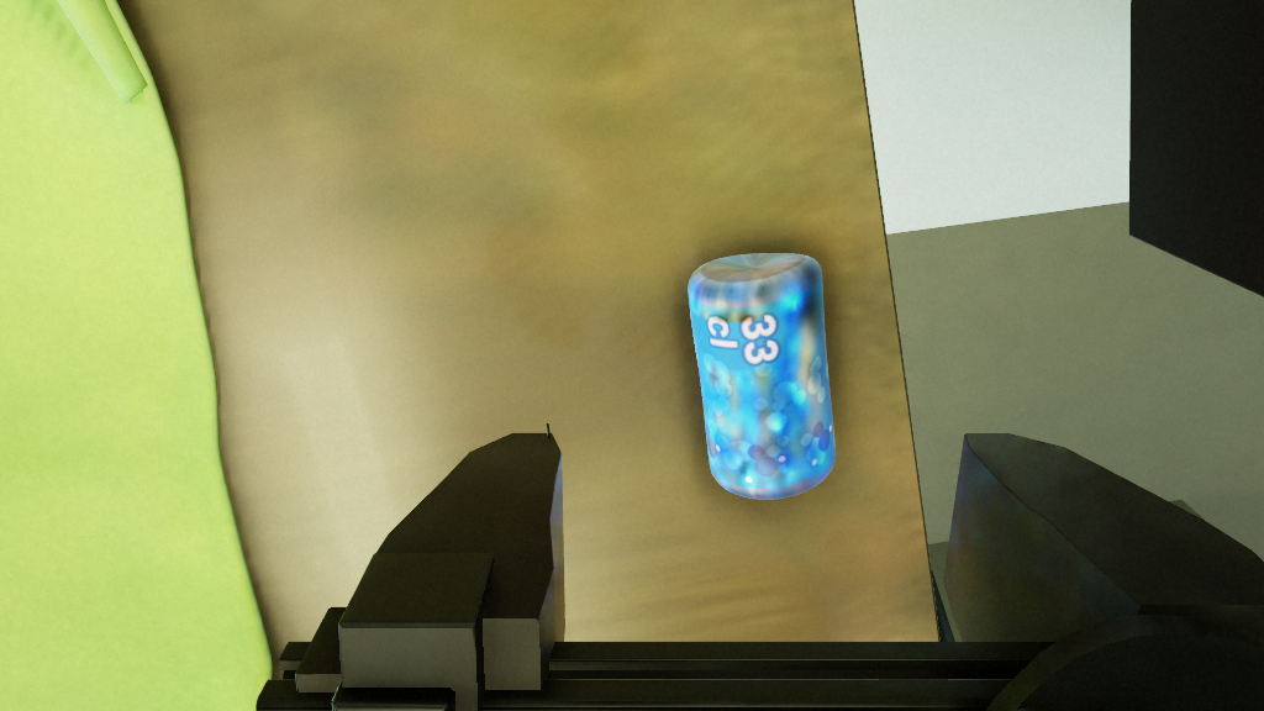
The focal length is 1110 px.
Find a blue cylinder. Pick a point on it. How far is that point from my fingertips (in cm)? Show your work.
Where the fingertips would meet: pixel (754, 518), depth ≈ 14.4 cm
Blue cylinder: pixel (773, 430), depth ≈ 17.6 cm
Ahead = object depth - fingertip depth = 17.6 - 14.4 = 3.2 cm
Right of the fingertips ≈ 0.6 cm
Down from the fingertips ≈ -0.9 cm
Total distance = sqrt(ahead^2 + right^2 + down^2) = sqrt(3.2^2 + 0.6^2 + (-0.9)^2) = 3.4 cm
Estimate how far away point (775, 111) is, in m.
0.182
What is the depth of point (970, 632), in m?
0.131
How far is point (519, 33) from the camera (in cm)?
17.7
